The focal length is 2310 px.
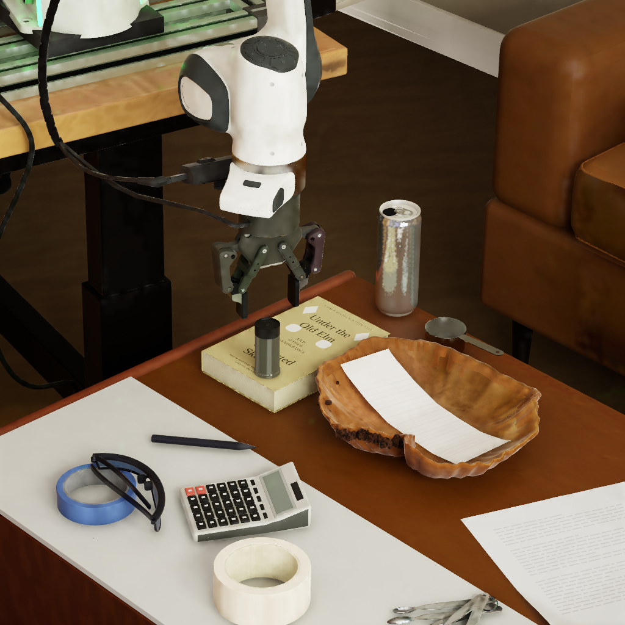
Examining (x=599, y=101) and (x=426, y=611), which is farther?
(x=599, y=101)

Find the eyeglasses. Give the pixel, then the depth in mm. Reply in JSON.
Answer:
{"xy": [102, 459], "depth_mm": 2681}

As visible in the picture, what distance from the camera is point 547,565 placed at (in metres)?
2.606

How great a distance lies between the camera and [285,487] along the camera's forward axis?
8.768ft

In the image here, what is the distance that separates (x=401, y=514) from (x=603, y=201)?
0.903m

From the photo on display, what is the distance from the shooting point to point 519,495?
2727mm

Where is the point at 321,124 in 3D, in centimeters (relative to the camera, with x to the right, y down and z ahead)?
(1.8, -37.8, 464.1)

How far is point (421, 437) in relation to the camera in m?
2.807

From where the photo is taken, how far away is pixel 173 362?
297.4cm

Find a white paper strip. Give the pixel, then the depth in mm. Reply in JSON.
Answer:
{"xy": [373, 372], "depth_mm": 2895}

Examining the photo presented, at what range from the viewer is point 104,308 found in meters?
3.138

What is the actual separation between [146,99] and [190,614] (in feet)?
2.552

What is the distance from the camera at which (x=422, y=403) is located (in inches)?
113.11

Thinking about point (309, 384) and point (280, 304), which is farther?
point (280, 304)

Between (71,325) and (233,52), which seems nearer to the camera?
(233,52)

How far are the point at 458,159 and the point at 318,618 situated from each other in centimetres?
212.3

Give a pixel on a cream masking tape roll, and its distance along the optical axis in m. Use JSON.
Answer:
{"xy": [243, 556], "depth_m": 2.542}

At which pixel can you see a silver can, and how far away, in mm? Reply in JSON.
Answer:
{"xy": [402, 283], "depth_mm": 3052}

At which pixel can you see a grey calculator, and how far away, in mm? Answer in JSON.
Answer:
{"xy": [206, 513], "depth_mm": 2642}

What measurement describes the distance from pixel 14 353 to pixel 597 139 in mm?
1042

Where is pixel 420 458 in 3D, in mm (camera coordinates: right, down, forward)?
(126, 171, 2699)

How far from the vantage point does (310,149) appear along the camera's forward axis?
14.900 feet
